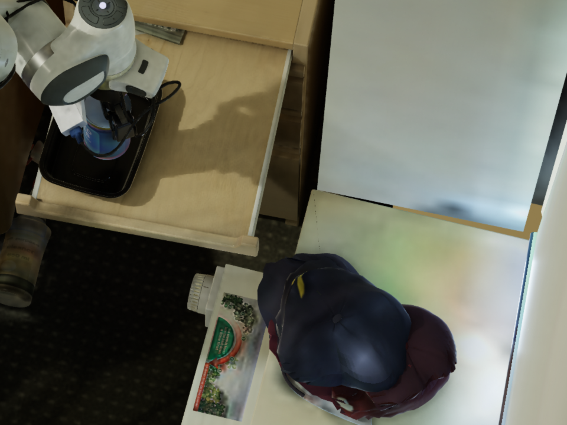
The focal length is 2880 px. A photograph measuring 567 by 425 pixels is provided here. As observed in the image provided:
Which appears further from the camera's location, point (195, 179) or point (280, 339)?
point (195, 179)

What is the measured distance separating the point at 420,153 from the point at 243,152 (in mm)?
408

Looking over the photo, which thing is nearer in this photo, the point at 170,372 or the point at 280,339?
the point at 280,339

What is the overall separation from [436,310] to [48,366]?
1.021 metres

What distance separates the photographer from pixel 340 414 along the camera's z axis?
4269mm

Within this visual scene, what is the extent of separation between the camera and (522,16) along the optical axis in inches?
147.67

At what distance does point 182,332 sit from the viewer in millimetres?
5151

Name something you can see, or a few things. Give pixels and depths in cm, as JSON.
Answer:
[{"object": "dark red cap", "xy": [419, 375], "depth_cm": 417.4}, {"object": "dark blue cap", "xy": [350, 340], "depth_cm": 414.3}]

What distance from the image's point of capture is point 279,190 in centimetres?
506.1

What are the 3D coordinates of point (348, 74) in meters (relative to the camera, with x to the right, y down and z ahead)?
(0.091, -0.193, 4.019)

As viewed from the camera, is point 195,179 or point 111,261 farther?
point 111,261

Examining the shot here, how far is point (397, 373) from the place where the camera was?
415.8 centimetres

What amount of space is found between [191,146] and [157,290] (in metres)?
0.704

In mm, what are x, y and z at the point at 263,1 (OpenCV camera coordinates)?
(-32, -336, 4587)

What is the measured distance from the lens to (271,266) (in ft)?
14.147

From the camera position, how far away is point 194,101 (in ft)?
14.956

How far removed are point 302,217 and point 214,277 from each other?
2.377 ft

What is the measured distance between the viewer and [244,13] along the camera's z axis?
15.021 feet
